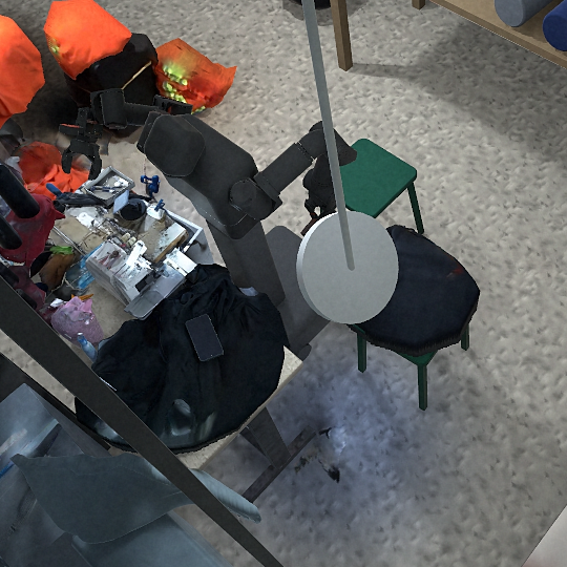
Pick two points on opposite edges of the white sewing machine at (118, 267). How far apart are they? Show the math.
True span ≈ 19.6 cm
Edge pixels: (98, 247), (141, 290)
Span in pixels = √((141 − 98)² + (290 − 247)²) = 61 px
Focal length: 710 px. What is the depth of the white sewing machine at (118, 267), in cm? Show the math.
Depth = focal length × true span ÷ span in pixels = 710 × 19.6 ÷ 61 = 228.1 cm
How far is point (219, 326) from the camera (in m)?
2.333
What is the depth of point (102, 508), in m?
1.977
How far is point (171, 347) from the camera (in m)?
2.268
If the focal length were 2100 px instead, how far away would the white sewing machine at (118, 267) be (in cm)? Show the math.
Depth = focal length × true span ÷ span in pixels = 2100 × 19.6 ÷ 61 = 674.8 cm
